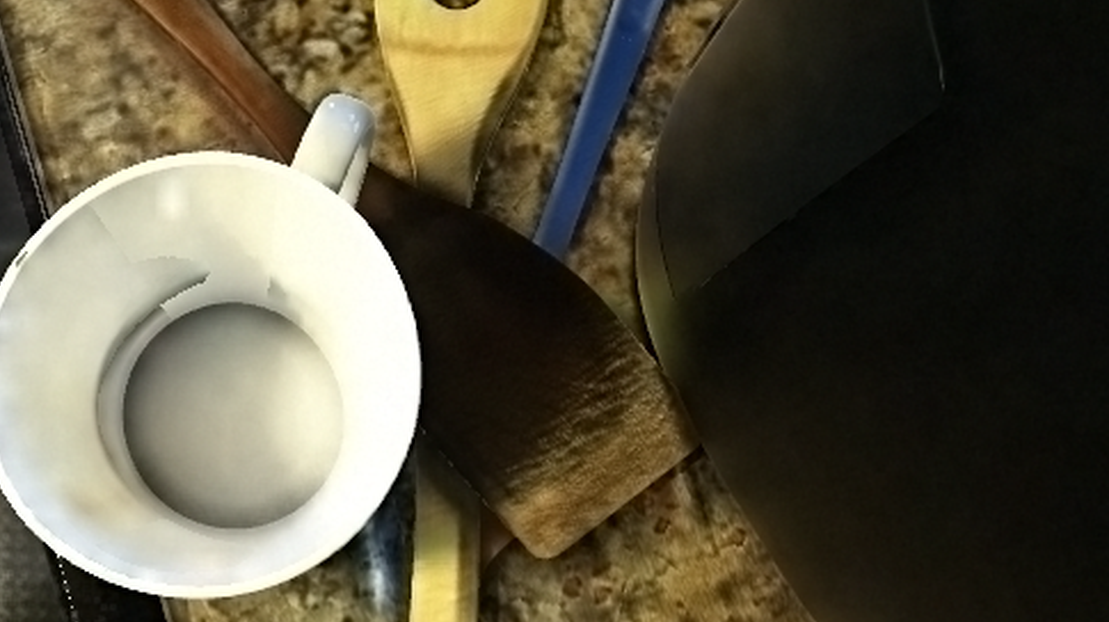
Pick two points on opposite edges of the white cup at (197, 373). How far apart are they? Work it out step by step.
Physical span ≈ 9.0 cm
Opposite edges: (197, 153), (197, 599)
Apparent span = 599 - 153 = 446 px
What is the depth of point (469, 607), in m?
0.340
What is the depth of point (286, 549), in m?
0.240
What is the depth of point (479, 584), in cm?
35.0
